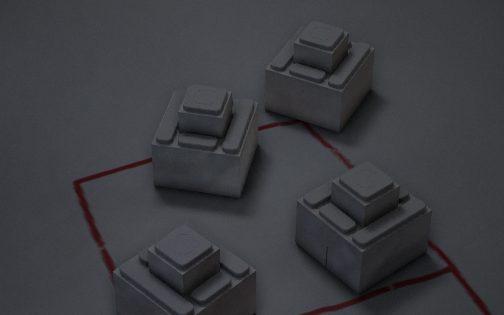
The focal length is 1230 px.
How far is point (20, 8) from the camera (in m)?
0.534
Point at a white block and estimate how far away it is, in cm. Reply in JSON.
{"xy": [371, 228], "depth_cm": 39.8}
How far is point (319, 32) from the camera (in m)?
0.466
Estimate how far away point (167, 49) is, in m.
0.511
